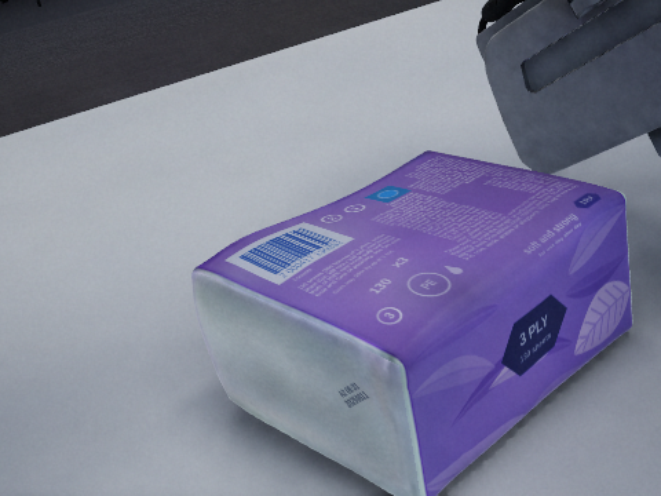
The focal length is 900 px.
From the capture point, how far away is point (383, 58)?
0.765 meters

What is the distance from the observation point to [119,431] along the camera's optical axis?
14.26 inches

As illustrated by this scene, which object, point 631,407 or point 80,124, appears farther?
point 80,124

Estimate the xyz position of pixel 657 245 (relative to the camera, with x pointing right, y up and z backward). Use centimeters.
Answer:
(14.9, 0.1, -41.3)

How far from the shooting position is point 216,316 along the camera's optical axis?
0.324 m

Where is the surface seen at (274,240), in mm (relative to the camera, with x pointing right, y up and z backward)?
(-21, 3, -335)

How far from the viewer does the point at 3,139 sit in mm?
762

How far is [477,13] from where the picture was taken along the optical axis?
0.841 metres

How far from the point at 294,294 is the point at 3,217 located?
1.194 feet

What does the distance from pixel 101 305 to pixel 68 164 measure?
0.242 metres

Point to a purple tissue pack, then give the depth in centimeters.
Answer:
(344, 342), 27.8 centimeters

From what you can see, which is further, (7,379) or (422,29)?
(422,29)

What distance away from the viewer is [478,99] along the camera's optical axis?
0.630m

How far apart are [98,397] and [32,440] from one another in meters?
0.033

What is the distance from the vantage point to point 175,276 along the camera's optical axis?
0.476 m

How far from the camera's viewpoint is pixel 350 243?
326 mm

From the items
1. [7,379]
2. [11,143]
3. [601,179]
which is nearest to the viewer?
[7,379]

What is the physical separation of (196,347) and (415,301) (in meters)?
0.152
